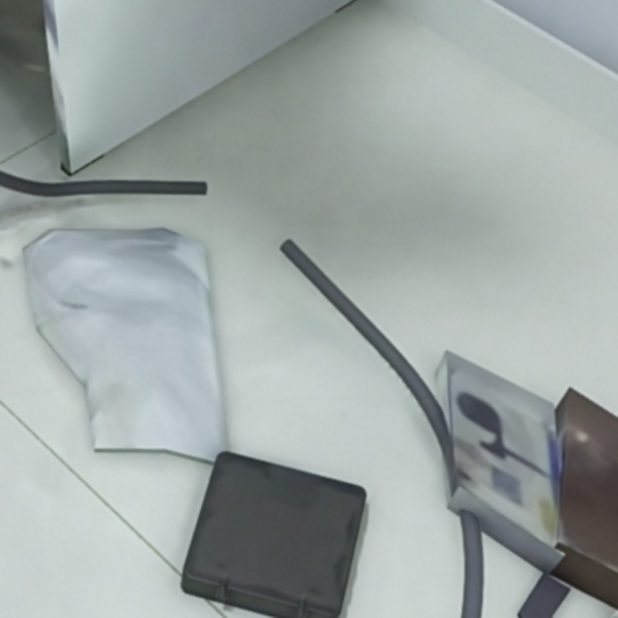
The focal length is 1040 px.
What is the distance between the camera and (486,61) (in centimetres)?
123.0

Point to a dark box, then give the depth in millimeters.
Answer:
(257, 552), 774 millimeters

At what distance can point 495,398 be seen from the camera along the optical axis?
88.7cm

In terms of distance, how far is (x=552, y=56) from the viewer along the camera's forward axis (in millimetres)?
1169

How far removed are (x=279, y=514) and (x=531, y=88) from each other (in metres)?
0.642

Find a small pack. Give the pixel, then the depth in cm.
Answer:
(512, 486), 83.6 cm

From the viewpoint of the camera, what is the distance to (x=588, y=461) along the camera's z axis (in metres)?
0.850

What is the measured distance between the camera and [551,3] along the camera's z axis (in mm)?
1145

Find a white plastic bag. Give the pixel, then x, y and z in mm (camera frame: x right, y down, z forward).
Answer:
(123, 335), at (-158, 23, 870)

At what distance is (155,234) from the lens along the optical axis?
0.960 meters

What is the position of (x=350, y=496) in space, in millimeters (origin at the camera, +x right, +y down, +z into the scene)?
(32, 148, 817)

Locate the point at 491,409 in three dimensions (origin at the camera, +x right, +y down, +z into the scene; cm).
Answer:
(15.1, 8.5, 88.0)

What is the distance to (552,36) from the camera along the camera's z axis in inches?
45.90

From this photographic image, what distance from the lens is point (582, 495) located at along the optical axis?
2.720ft

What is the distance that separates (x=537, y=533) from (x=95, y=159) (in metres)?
0.556

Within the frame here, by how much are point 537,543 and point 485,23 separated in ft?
2.088

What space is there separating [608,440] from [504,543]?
121 millimetres
